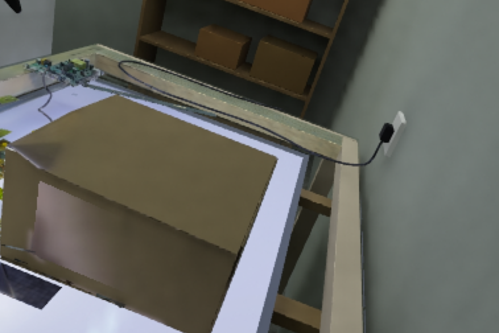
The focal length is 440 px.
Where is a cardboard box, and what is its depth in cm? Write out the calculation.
Position in the image: (79, 202)
Edges: (5, 158), (242, 251)
Apparent size = √((242 − 5)² + (251 − 158)²) = 255 px
True size ≈ 28.6 cm
Distance = focal length × true size / apparent size = 440 × 28.6 / 255 = 49.3 cm
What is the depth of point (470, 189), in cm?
55.2
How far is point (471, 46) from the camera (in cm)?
75.1
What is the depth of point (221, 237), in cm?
46.7
